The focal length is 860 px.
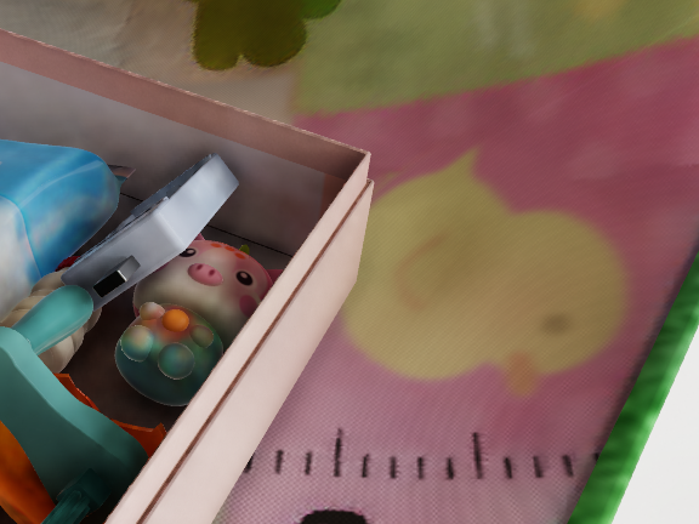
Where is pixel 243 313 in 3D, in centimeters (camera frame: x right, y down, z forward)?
(-3.7, 1.8, 29.8)

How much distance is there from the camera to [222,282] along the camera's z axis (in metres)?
0.299

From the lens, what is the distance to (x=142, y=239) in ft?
0.948

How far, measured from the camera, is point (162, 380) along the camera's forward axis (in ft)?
0.943

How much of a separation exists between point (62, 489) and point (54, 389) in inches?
1.21

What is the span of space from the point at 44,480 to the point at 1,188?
0.360 feet

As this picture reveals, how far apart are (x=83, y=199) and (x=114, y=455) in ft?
0.401

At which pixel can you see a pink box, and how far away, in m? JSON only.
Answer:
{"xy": [226, 432], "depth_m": 0.259}

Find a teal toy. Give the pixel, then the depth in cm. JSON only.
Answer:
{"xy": [38, 411], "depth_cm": 24.9}

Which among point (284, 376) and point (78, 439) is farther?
point (284, 376)

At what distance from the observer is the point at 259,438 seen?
302 mm

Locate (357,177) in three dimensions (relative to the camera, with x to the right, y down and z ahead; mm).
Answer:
(3, -31, 319)

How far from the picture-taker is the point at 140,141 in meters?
0.367

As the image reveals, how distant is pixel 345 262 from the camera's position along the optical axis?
338 mm

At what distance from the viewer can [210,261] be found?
0.305 m

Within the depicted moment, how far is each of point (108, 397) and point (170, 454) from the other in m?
0.091

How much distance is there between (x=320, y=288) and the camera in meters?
0.313

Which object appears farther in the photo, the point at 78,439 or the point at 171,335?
the point at 171,335

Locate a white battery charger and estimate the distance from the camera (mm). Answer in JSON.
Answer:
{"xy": [125, 250], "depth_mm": 291}
